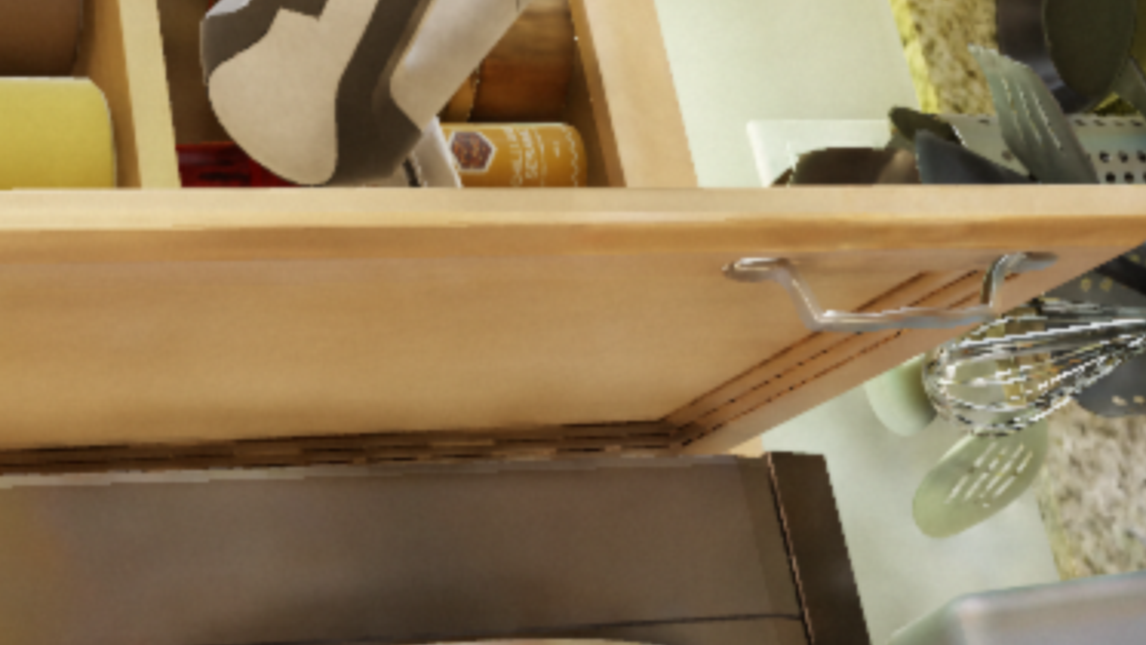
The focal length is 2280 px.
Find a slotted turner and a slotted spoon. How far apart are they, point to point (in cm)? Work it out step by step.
Slotted turner: pixel (1061, 167), depth ≈ 127.8 cm
Slotted spoon: pixel (950, 517), depth ≈ 132.4 cm
Offset in the image plane ≈ 21.0 cm
Depth offset = 132.4 - 127.8 = 4.6 cm
Straight-line distance = √(offset in the image plane² + depth offset²) = √(21.0² + 4.6²) = 21.5 cm
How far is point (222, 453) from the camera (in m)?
0.95
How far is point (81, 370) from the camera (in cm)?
80.7
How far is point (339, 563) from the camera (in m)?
0.89
